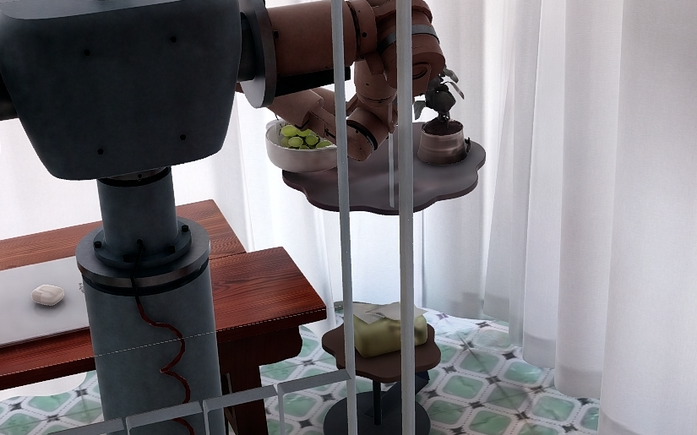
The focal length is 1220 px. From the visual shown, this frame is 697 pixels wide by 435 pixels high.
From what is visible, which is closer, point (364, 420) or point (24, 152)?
point (24, 152)

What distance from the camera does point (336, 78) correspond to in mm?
1265

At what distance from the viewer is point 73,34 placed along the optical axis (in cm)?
143.0

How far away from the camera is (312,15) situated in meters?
1.602

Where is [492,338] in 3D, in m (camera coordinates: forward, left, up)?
(2.976, -0.350, -0.294)

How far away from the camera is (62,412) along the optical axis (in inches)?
108.68

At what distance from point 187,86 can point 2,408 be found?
1526mm

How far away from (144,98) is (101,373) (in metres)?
0.441

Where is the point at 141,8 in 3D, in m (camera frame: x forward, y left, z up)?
(1.454, 0.246, 0.249)

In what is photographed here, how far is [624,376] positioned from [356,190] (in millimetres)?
611

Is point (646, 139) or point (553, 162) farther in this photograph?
point (553, 162)

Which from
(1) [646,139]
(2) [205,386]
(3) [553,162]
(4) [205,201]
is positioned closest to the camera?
(2) [205,386]

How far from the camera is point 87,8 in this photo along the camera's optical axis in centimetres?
145.1

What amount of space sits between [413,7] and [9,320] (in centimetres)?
95.7

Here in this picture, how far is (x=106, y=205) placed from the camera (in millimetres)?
1617

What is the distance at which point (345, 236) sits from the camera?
1.338 meters

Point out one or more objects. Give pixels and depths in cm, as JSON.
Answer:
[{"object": "potted plant", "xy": [449, 146], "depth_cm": 233.1}, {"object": "small white rounded case", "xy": [52, 295], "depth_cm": 216.1}]

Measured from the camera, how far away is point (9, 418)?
274.6cm
